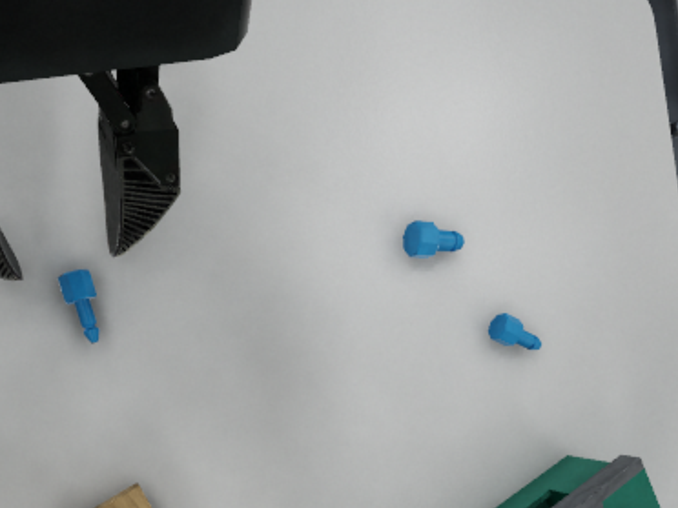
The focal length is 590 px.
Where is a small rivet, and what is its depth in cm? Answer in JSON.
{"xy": [75, 286], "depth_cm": 28.4}
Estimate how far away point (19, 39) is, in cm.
6.8
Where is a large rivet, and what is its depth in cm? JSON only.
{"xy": [427, 233], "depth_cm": 35.4}
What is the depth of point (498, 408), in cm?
39.1
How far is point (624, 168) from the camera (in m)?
0.45
